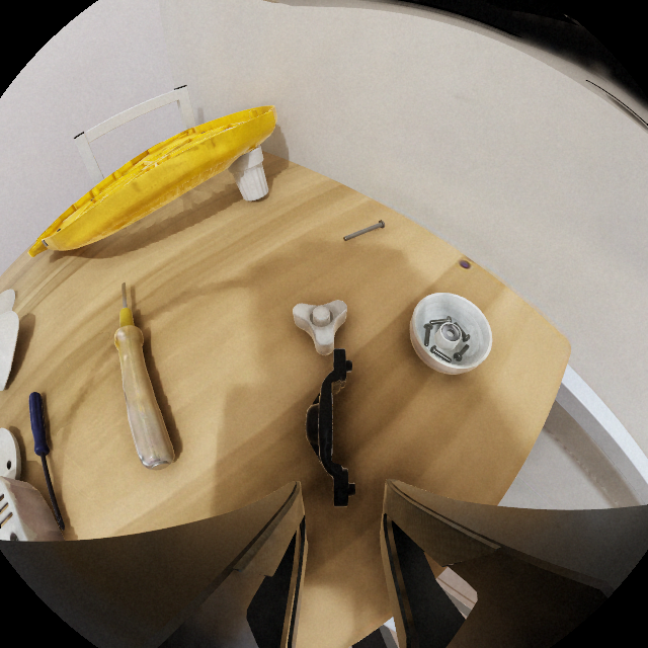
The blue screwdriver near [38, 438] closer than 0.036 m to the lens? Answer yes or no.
No.
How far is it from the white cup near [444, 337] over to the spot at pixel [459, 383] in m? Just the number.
0.022
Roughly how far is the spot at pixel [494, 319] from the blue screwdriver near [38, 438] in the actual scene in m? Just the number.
0.260
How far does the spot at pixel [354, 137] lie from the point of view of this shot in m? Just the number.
0.175
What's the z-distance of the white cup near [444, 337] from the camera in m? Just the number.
0.112
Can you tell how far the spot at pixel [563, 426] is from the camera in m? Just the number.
0.164
